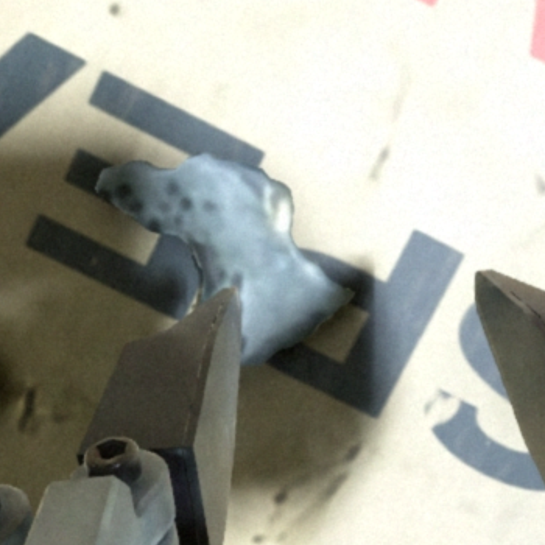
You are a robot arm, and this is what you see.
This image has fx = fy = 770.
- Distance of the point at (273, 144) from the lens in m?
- Roughly 0.188 metres.
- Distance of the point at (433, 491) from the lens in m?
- Roughly 0.196 metres.
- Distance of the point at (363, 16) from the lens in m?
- Roughly 0.183 metres.
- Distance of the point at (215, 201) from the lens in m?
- Roughly 0.184 metres.
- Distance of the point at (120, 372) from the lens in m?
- Roughly 0.098 metres.
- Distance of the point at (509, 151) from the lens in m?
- Roughly 0.185 metres.
